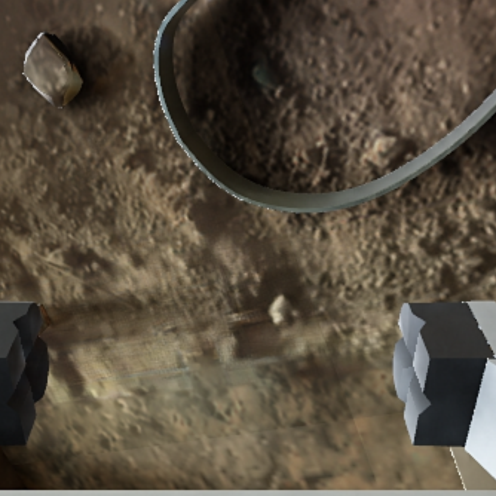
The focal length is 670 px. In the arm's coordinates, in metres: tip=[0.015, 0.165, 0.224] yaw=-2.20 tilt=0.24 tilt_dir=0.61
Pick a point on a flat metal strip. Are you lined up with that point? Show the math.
Flat metal strip: at (162, 79)
Where the gripper would land: (350, 50)
Error right in the picture ≈ -0.103 m
Error up in the picture ≈ -0.017 m
Picture right, in the arm's axes = (cos(yaw), sin(yaw)) = (cos(-2.20), sin(-2.20)) = (-0.589, -0.808)
Picture up, in the arm's axes = (-sin(yaw), cos(yaw)) = (0.808, -0.589)
Move = error right * picture right + error up * picture up = -0.103 * (-0.589, -0.808) + (-0.017) * (0.808, -0.589) = (0.047, 0.093) m
New position = tip + move = (0.015, 0.165) + (0.047, 0.093) = (0.062, 0.258) m
Distance to move = sqrt(0.047^2 + 0.093^2) = 0.104 m
Lined up (within 0.02 m)? 0.104 >= 0.02, so no
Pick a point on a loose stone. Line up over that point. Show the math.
Loose stone: at (45, 66)
Where the gripper would land: (350, 50)
Error right in the picture ≈ -0.178 m
Error up in the picture ≈ -0.013 m
Picture right, in the arm's axes = (cos(yaw), sin(yaw)) = (cos(-2.20), sin(-2.20)) = (-0.589, -0.808)
Picture up, in the arm's axes = (-sin(yaw), cos(yaw)) = (0.808, -0.589)
Move = error right * picture right + error up * picture up = -0.178 * (-0.589, -0.808) + (-0.013) * (0.808, -0.589) = (0.094, 0.151) m
New position = tip + move = (0.015, 0.165) + (0.094, 0.151) = (0.109, 0.316) m
Distance to move = sqrt(0.094^2 + 0.151^2) = 0.178 m
Lined up already (within 0.02 m)? 0.178 >= 0.02, so no
